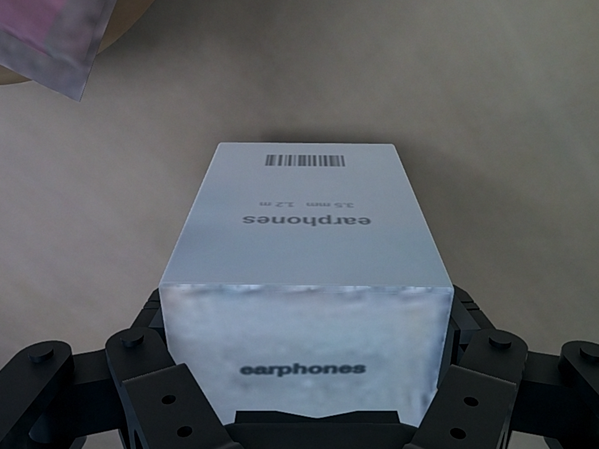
- the point at [313, 102] observed depth: 215 mm
- the point at [575, 141] observed depth: 223 mm
- the point at [265, 125] observed depth: 219 mm
- the point at [532, 280] observed depth: 260 mm
- the point at [262, 412] observed depth: 98 mm
- the point at [146, 205] observed depth: 239 mm
